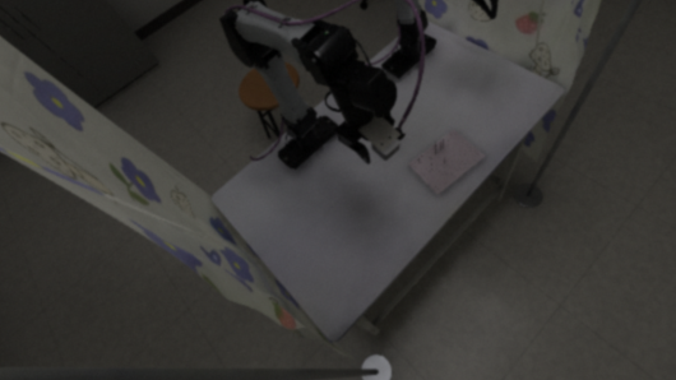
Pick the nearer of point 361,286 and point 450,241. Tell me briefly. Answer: Point 361,286.
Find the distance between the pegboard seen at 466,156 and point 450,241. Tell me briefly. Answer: Just about 60 cm.
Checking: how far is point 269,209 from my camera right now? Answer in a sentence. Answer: I'd say 103 cm.
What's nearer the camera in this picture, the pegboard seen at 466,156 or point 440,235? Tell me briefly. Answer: Going with the pegboard seen at 466,156.
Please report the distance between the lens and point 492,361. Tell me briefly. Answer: Close to 133 cm.
